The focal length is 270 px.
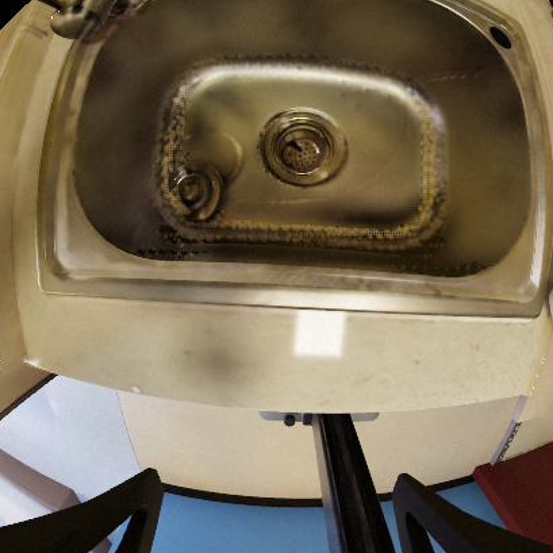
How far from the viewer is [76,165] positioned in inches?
7.33

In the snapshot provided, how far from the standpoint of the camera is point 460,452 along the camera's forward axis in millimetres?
1136

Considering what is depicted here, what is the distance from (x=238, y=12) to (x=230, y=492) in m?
1.842

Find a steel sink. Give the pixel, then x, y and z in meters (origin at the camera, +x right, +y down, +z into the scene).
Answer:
(415,107), at (0.203, -0.260, 0.320)

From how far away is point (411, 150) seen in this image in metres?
0.337

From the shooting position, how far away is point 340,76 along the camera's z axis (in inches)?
12.46

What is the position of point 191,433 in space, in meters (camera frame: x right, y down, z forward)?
(-0.428, 0.753, 1.135)

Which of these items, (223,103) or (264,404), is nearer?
(264,404)

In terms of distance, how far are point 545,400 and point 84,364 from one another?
20.08 inches

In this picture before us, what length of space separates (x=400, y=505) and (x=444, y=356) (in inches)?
6.24

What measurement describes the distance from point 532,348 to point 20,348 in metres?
0.538

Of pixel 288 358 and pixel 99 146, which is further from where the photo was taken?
pixel 99 146

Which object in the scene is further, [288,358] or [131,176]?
[131,176]

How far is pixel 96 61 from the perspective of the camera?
0.547 feet

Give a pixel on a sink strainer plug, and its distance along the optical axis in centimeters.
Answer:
[194, 191], 33.9 centimeters

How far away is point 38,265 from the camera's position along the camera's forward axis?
18.3cm

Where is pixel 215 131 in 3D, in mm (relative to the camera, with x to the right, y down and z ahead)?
(-87, -205, 344)

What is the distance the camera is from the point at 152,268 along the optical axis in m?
0.191

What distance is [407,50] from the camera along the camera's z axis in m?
0.239
